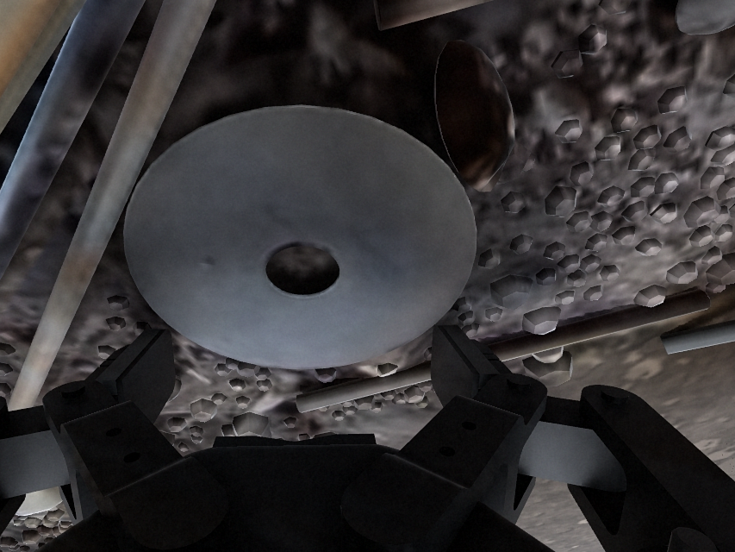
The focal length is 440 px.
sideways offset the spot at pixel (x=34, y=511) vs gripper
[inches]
5.1 inches left.
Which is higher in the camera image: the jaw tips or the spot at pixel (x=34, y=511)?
The jaw tips.
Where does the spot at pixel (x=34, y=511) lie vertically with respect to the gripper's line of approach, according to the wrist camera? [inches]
3.9 inches down.
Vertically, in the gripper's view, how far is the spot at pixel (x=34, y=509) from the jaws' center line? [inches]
3.8 inches down.
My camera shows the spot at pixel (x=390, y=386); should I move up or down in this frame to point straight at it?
Down.
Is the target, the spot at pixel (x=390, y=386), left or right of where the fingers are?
Right.
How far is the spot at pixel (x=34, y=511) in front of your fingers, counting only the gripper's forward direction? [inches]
Roughly 1.4 inches.
